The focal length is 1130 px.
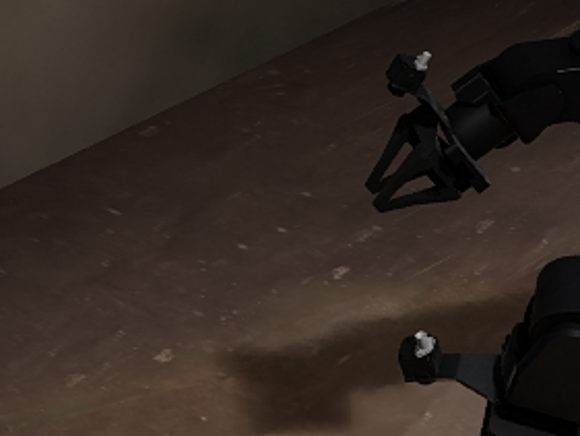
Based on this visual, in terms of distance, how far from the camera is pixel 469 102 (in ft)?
3.358

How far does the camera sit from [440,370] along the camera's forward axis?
804 mm

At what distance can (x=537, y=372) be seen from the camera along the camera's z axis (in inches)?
28.93

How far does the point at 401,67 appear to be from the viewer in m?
0.993

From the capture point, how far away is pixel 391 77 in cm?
100.6

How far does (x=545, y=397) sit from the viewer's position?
2.450 feet

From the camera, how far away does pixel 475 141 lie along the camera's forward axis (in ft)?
3.381

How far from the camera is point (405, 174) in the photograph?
1038mm
